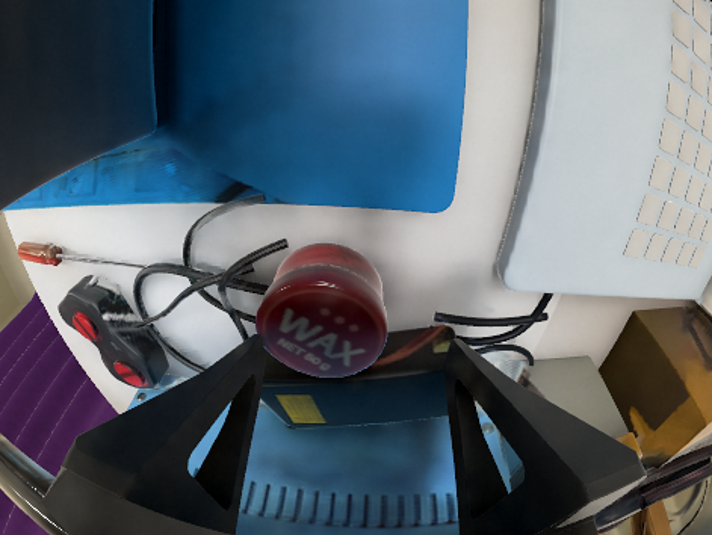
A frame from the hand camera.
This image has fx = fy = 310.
viewer distance to pixel 424,346 (m) = 0.15
point-to-point distance the red round tin at 345,262–the red handled screwdriver at 46,250 (m) = 0.20
distance between pixel 334,402 and pixel 424,346 (m) = 0.05
